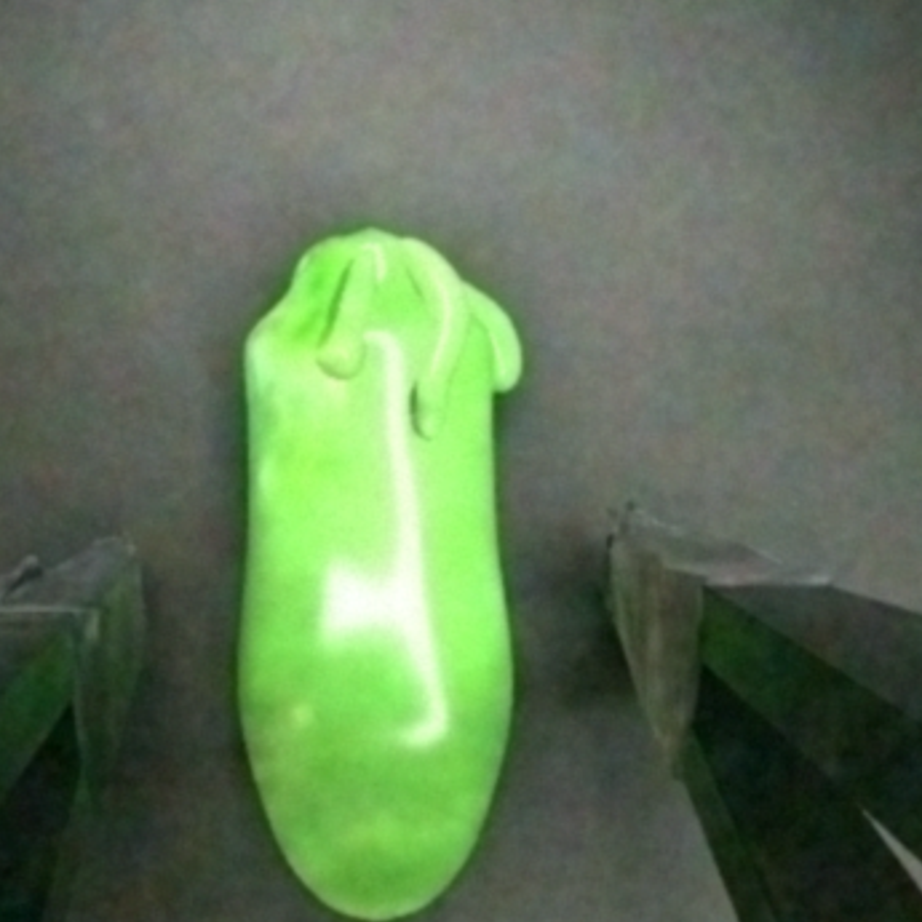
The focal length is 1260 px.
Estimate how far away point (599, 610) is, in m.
0.16
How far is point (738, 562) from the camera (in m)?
0.12
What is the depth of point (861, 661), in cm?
9.5
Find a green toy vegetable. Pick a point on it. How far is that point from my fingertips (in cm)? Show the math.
Where the fingertips would meet: at (365, 550), depth ≈ 14.8 cm
Green toy vegetable: at (364, 704), depth ≈ 13.0 cm
Ahead = object depth - fingertip depth = 13.0 - 14.8 = -1.8 cm
Right of the fingertips ≈ 0.0 cm
Down from the fingertips ≈ 1.4 cm
Distance = sqrt(ahead^2 + right^2 + down^2) = sqrt((-1.8)^2 + 0.0^2 + 1.4^2) = 2.3 cm
